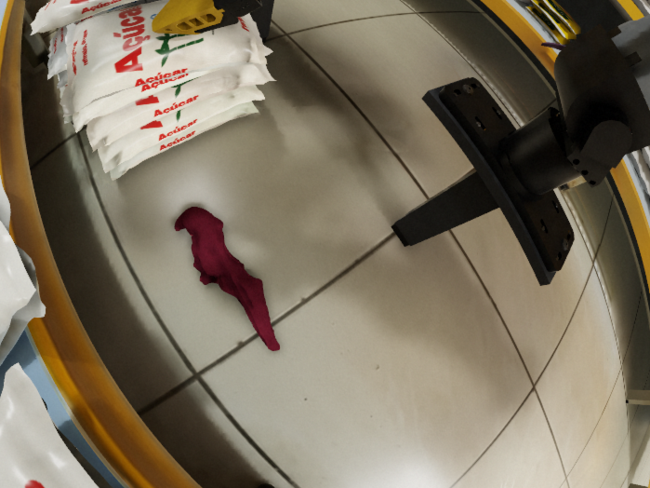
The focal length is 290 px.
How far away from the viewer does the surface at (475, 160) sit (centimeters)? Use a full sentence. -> From the viewpoint of this photo, the surface at (475, 160) is 22.7 cm away.
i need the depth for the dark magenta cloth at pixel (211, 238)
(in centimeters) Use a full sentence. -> In this image, the depth of the dark magenta cloth at pixel (211, 238) is roughly 35.0 cm.
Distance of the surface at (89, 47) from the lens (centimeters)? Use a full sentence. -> The distance from the camera to the surface at (89, 47) is 17.7 cm.
